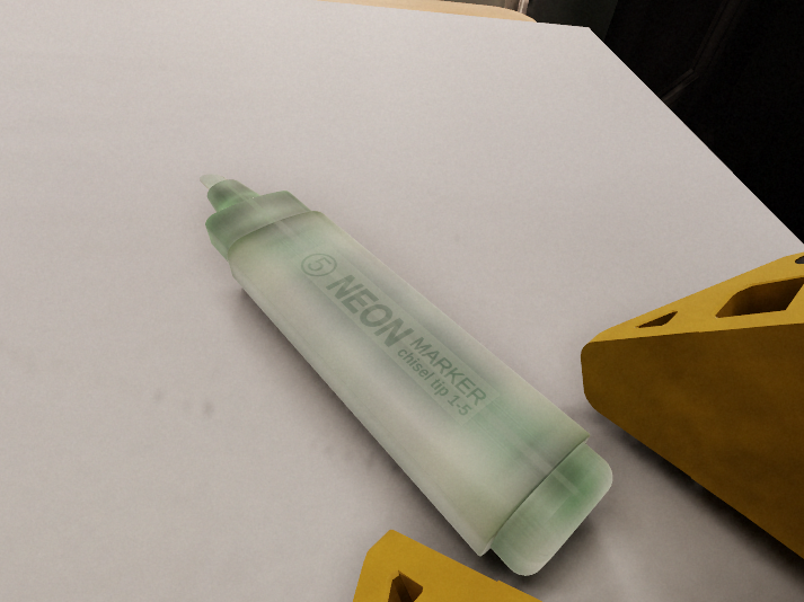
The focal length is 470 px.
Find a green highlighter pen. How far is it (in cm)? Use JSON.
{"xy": [454, 426], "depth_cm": 7.1}
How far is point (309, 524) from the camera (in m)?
0.073
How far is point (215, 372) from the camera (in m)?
0.088
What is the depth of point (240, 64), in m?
0.173
